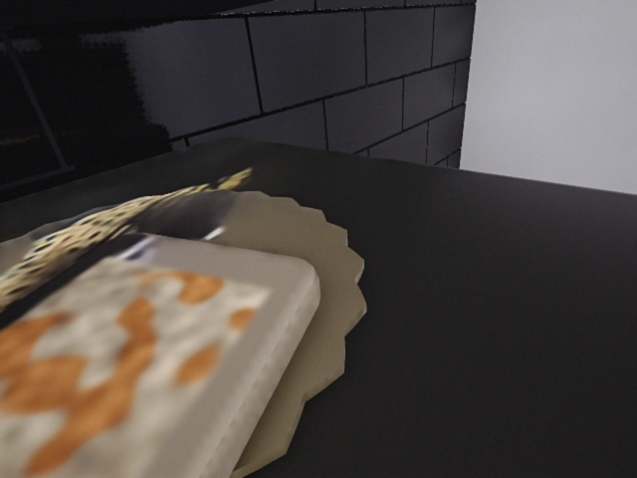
**Can you tell how far the surface at (634, 17) is from the camera?
[a] 33.0 centimeters [b] 59.5 centimeters**
b

**Seen from the camera, which is farther off, the surface at (571, 353) or the surface at (76, 191)?
[a] the surface at (571, 353) [b] the surface at (76, 191)**
b

**Checking: how far is the surface at (497, 10) from my camera right now?
[a] 50.0 centimeters [b] 102.5 centimeters [c] 71.6 centimeters [d] 146.7 centimeters**
c

**Please tell me the depth of the surface at (397, 142) as seen from the camera.
[a] 95.3 centimeters [b] 65.3 centimeters**
b

**Give an estimate of the distance between the surface at (76, 191) and the surface at (634, 17).
[a] 23.3 centimeters [b] 84.4 centimeters [c] 160.7 centimeters [d] 44.3 centimeters**
b

**How far apart, point to point, are the surface at (397, 142) and the surface at (60, 218)?
[a] 98.3 centimeters [b] 56.8 centimeters**
b

